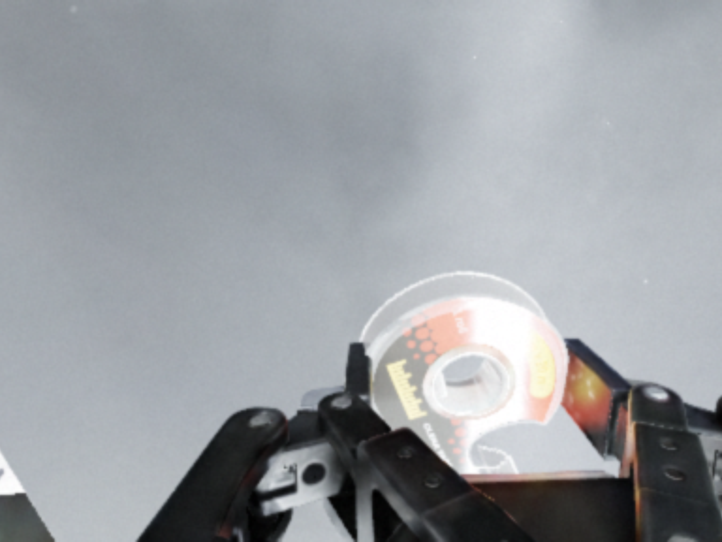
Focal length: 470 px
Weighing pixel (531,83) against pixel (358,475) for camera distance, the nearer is pixel (358,475).
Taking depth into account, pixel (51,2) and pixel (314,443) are 19.2 cm apart.
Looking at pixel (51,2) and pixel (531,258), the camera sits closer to pixel (51,2).
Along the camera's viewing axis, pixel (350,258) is 23.3 cm out.
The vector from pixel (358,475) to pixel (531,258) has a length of 16.8 cm.
